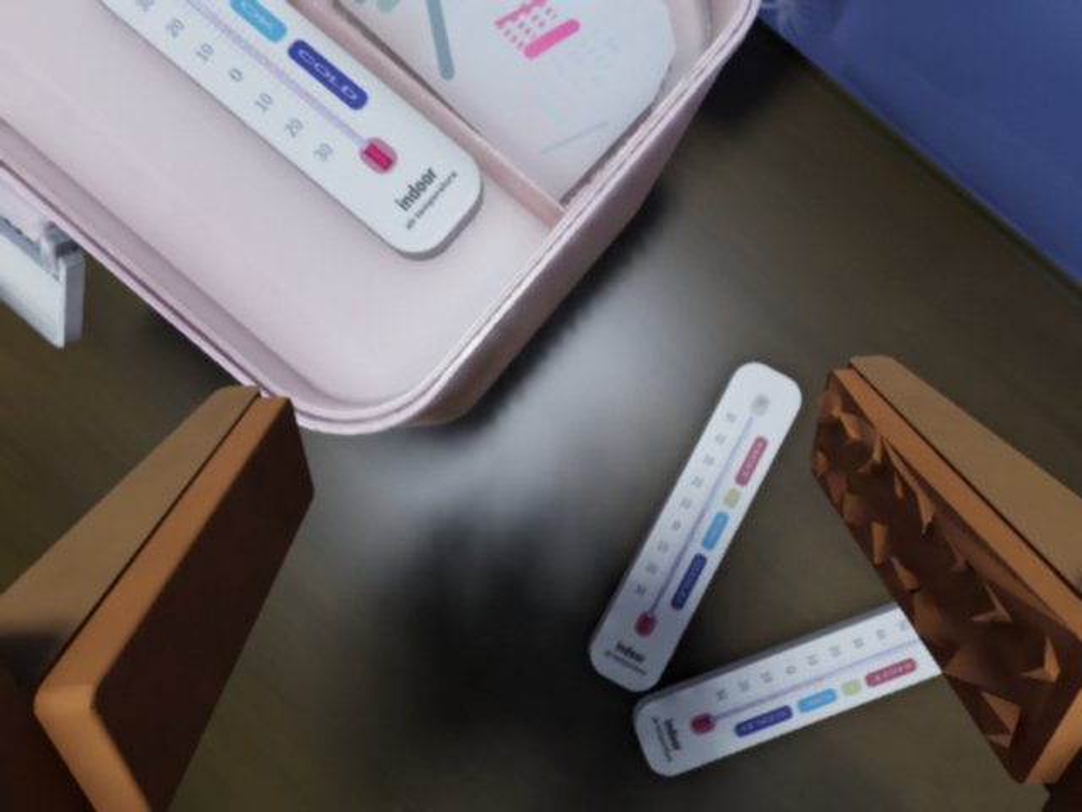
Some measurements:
- please estimate depth for the pink medical kit near (350, 427)
Answer in centimeters.
= 14.9
- check: width of the white thermometer near (685, 533) < 2 centimetres? True or false?
= False.
- what is distance between the pink medical kit near (350, 427) and the white thermometer near (685, 533)
Answer in centimeters.
= 16.7
- Sanity check: how long is the white thermometer near (685, 533) really (centimeters)?
= 14.4
